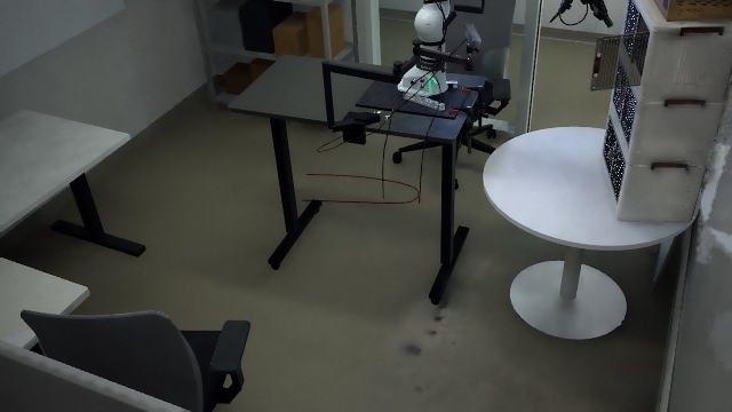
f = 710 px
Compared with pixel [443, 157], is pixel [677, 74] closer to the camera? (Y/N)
Y
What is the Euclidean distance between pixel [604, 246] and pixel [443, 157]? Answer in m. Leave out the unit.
0.88
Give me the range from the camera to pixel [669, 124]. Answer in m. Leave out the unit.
2.60
